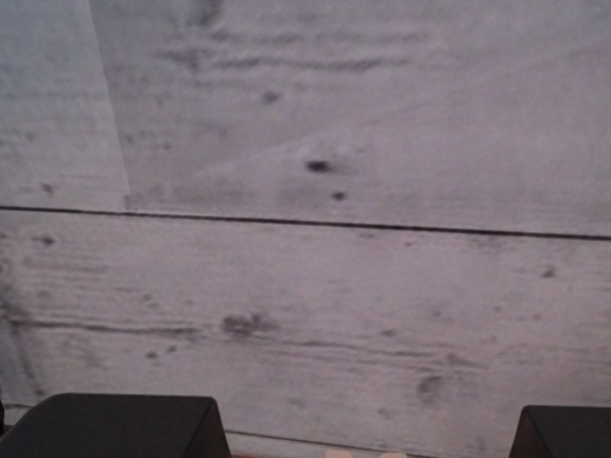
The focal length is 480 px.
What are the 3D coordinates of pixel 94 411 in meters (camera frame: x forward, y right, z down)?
(0.049, -0.021, 0.018)

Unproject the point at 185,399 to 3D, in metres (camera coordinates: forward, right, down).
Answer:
(0.050, -0.012, 0.018)

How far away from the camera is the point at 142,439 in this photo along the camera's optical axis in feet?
0.149

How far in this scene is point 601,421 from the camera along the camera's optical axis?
0.044m

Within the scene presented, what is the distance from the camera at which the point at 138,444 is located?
4.5 centimetres

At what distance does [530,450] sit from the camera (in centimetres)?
4.5

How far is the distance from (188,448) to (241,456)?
0.199 meters

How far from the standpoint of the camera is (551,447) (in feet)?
0.135

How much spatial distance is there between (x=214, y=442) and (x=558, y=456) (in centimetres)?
3.3

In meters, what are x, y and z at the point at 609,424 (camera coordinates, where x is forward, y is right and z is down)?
(0.043, 0.028, 0.018)

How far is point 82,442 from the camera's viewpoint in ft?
0.149

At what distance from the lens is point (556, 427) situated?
0.043 meters

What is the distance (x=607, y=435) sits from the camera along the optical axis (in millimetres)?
42

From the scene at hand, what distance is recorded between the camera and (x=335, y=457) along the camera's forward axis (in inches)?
5.51
